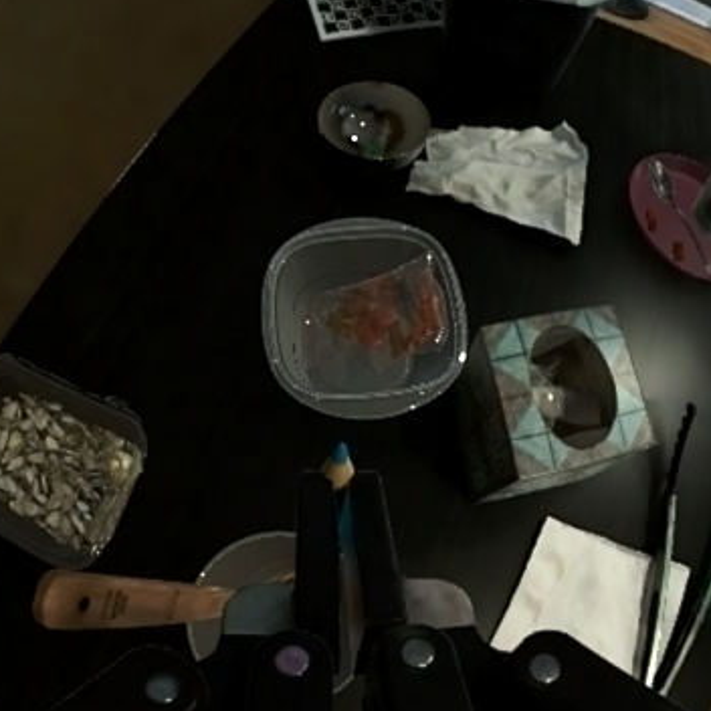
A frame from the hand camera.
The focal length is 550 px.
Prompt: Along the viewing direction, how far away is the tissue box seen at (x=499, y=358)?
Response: about 37.3 centimetres

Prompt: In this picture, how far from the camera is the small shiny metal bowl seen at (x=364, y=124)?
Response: about 60.7 centimetres

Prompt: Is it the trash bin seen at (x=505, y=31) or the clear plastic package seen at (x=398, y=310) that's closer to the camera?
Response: the clear plastic package

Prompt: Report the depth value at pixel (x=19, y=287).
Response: about 49.7 centimetres

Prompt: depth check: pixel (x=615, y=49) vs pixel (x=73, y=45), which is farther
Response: pixel (x=615, y=49)

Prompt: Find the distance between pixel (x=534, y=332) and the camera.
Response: about 38.1 centimetres

